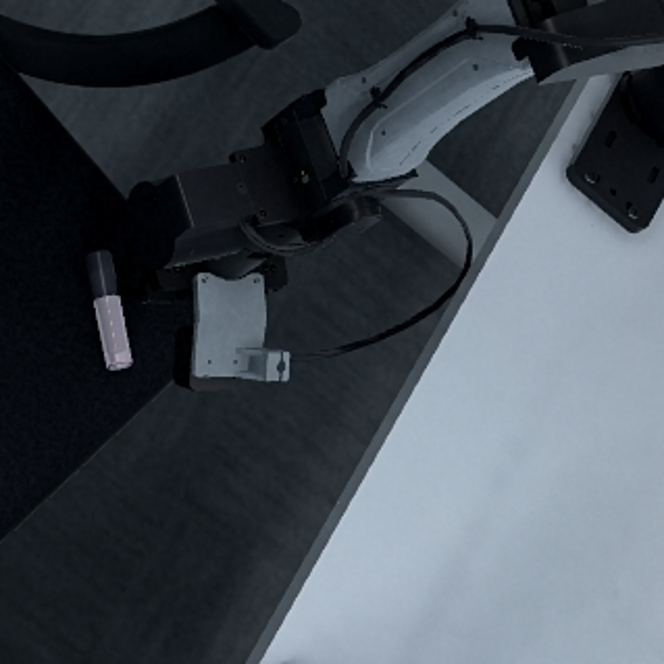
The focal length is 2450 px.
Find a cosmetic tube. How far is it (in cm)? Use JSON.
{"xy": [115, 354], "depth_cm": 180.2}
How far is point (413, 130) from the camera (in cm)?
144.4
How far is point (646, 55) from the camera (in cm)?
136.2
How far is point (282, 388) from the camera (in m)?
2.469
